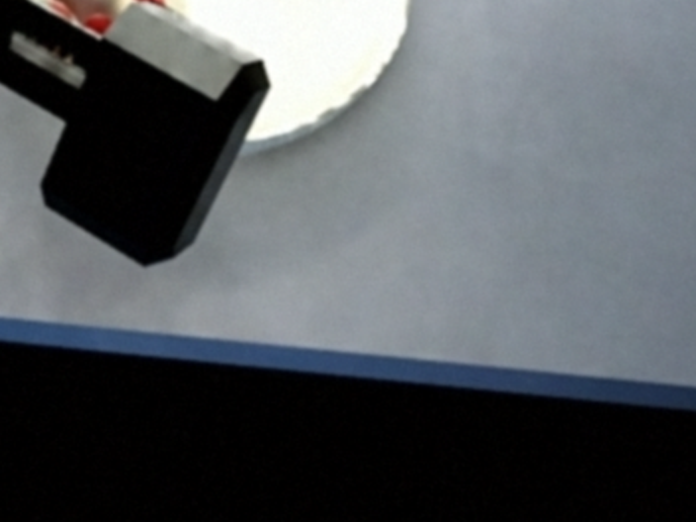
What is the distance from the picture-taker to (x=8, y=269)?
0.33 m

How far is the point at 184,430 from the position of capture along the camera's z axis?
3.508 ft

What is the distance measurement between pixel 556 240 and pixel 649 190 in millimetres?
52

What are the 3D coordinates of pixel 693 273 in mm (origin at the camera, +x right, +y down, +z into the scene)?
(135, 4, 384)

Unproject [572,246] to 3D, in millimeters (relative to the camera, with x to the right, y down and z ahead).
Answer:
(89, -7, 380)

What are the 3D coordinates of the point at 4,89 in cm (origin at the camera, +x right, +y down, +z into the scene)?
(-15.1, -7.5, 36.5)

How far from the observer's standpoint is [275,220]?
1.180ft

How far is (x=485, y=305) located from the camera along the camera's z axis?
35.9 cm

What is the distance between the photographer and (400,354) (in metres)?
0.34

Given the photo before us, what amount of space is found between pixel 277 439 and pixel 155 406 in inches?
6.10

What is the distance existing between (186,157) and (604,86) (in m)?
0.27

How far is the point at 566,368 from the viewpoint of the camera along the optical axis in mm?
353

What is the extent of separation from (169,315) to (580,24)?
249 millimetres

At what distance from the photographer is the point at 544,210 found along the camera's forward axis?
0.39 metres

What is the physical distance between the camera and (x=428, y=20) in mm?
426

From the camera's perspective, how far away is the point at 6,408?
103.6cm
